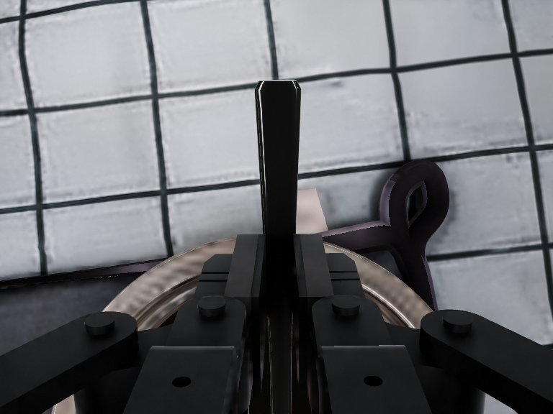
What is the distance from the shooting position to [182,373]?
0.089 m

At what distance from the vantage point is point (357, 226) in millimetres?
247

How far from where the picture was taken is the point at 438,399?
10.9cm

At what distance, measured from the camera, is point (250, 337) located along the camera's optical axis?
12.5 cm

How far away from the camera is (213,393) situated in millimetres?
84

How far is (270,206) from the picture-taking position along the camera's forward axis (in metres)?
0.154

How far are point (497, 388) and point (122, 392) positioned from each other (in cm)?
5.9

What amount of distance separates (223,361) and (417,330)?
0.043 metres

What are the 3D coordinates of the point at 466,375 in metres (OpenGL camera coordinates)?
(0.029, -0.026, -0.102)

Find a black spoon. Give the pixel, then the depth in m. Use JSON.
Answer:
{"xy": [276, 118], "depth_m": 0.147}

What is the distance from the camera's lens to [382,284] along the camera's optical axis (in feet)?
0.678

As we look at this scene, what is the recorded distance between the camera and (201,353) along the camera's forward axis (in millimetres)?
93

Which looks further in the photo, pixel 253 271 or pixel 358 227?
pixel 358 227

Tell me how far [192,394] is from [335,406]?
18 millimetres

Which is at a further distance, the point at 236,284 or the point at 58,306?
the point at 58,306

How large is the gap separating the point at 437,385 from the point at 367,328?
0.015 metres

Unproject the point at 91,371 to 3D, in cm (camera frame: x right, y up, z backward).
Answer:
(-2.9, -2.6, -10.3)
